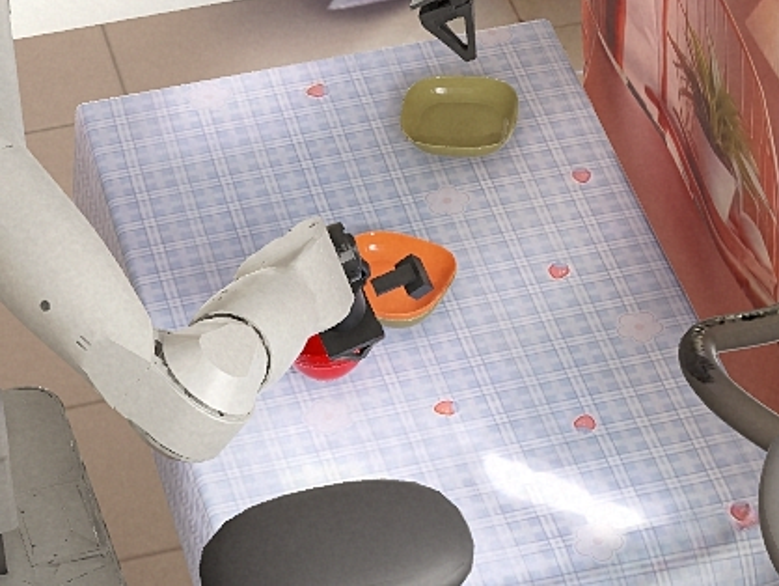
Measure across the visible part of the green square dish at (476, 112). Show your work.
True size: about 14.6 cm
Edge pixels: (401, 115), (517, 115)
Size in the image = 517 - 401 = 116 px
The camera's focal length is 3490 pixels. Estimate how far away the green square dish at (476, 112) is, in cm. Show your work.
Depth = focal length * true size / size in the image = 3490 * 14.6 / 116 = 439.3 cm
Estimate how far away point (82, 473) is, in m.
4.196
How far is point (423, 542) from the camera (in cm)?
326.7
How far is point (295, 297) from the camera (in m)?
3.524
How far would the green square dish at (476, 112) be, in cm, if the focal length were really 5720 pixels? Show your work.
Depth = focal length * true size / size in the image = 5720 * 14.6 / 116 = 719.9 cm
